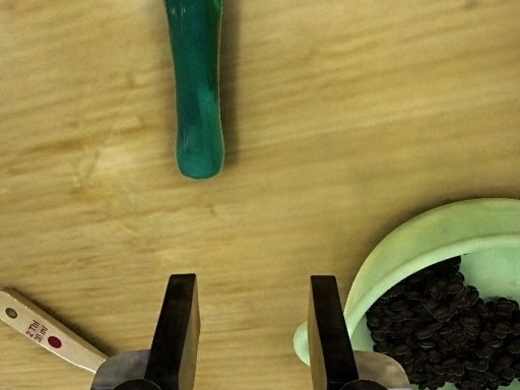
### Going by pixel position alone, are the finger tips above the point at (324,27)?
no

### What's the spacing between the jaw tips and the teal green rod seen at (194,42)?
11.9 centimetres

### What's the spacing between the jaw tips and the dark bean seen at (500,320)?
18.2 centimetres

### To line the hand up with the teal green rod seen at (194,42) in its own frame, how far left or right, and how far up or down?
left by 2.6 centimetres and up by 5.1 centimetres

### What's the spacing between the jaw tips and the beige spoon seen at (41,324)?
24.7 centimetres

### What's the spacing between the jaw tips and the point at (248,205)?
13.2 centimetres

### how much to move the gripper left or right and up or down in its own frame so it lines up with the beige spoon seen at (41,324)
left by 14.8 centimetres and down by 14.3 centimetres

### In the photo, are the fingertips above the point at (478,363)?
yes

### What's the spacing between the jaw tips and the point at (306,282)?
15.4 centimetres

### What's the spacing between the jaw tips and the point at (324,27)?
13.6 centimetres

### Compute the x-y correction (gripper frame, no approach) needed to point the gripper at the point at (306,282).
right by 3.0 centimetres and down by 9.2 centimetres

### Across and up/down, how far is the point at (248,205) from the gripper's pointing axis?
left by 0.5 centimetres and down by 4.2 centimetres

